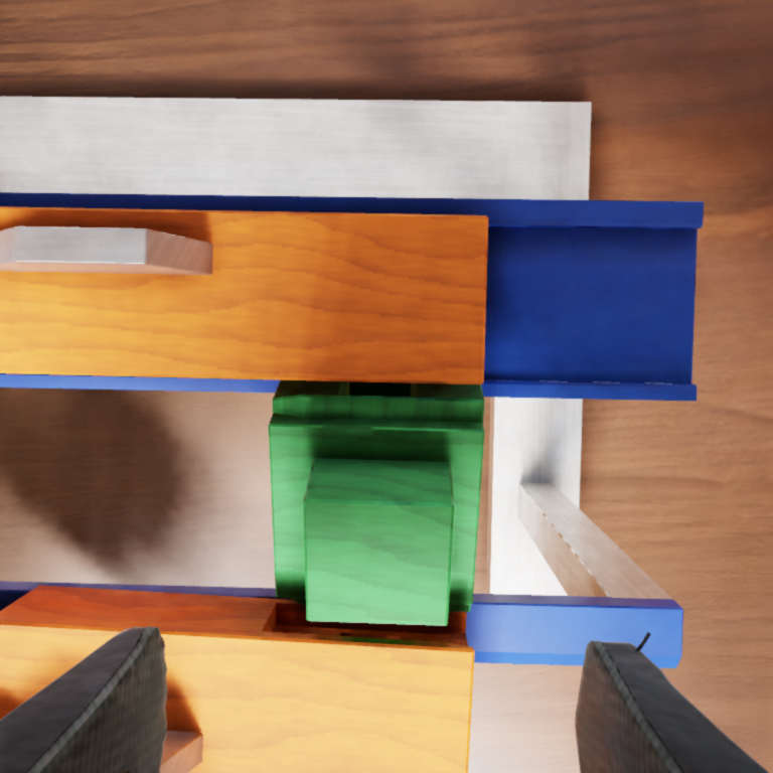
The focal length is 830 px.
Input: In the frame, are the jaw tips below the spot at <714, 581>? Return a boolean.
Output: True.
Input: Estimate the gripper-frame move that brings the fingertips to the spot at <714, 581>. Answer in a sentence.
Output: In the end effector's own frame, reaching the spot at <714, 581> takes a move of 11.6 cm right, 12.4 cm down and 17.2 cm forward.
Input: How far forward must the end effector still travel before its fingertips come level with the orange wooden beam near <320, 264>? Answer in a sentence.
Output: The approach-axis offset between the TCP and the orange wooden beam near <320, 264> is 5.3 cm.
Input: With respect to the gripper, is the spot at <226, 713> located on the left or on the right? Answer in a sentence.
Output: To center on the spot at <226, 713>, the arm must translate left.
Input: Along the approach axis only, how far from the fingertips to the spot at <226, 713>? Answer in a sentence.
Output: To be level with the spot at <226, 713>, the gripper must still advance 2.6 cm.
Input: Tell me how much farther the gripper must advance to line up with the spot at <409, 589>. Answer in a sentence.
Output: The along-axis distance from the fingertips to the spot at <409, 589> works out to 3.0 cm.
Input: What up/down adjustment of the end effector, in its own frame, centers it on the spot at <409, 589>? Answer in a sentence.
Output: The TCP, moving up or down in the end effector's frame to center on the spot at <409, 589>, needs to go 1.3 cm down.
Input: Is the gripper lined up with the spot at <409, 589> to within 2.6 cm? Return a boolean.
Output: True
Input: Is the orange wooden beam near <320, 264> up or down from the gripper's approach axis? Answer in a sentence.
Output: In the gripper frame, the vertical direction toward the orange wooden beam near <320, 264> is up.
